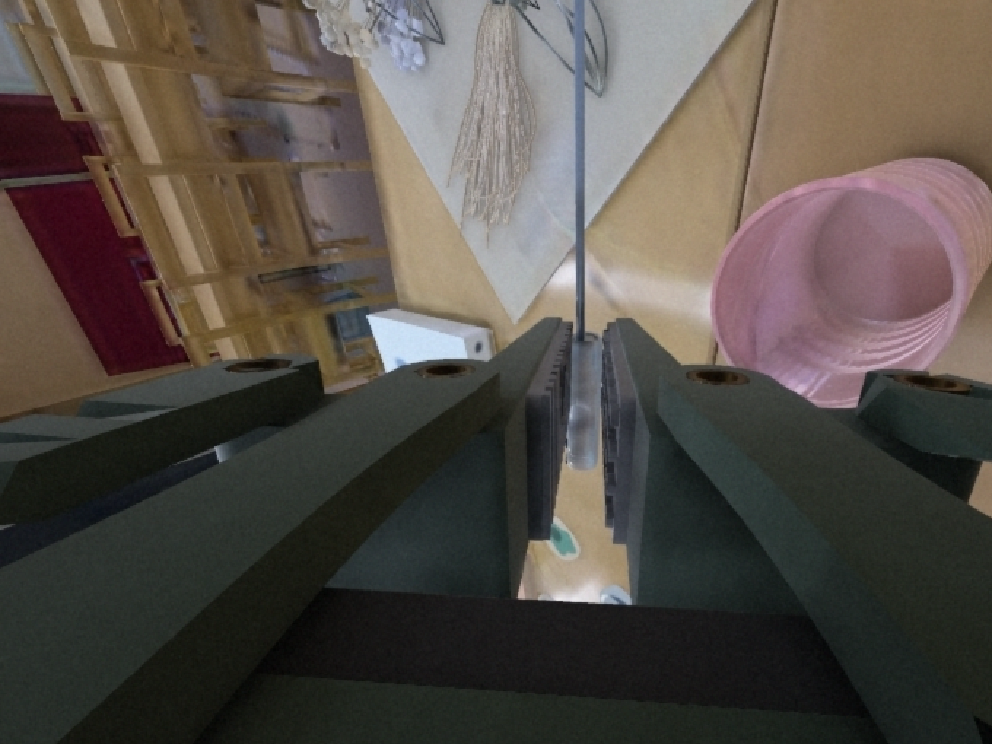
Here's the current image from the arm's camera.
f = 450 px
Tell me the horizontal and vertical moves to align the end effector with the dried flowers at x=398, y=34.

Approximately 17 cm left and 20 cm up.

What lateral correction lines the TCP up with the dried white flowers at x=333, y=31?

About 22 cm left.

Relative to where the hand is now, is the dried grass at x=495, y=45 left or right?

My answer: left.

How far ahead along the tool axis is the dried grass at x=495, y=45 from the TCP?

Approximately 28 cm.

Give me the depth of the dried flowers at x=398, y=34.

Somewhere near 38 cm.

